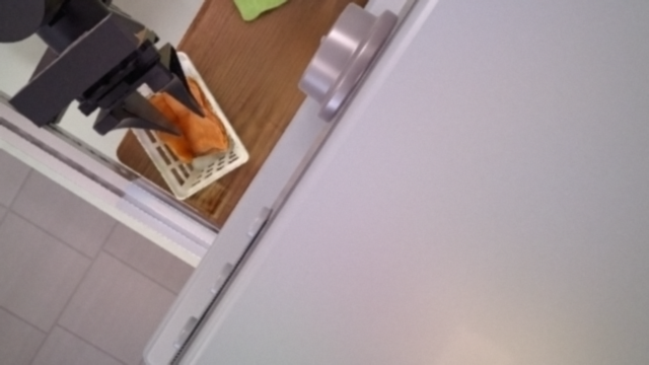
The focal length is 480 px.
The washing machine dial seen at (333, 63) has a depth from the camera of 170 millimeters.
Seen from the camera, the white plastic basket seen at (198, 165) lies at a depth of 619 millimeters.
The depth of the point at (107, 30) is 316 millimeters.
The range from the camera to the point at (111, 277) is 1546 millimeters.
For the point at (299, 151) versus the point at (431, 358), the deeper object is the point at (299, 151).
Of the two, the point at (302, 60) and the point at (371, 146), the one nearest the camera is the point at (371, 146).
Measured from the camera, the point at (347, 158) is 140 millimeters away.
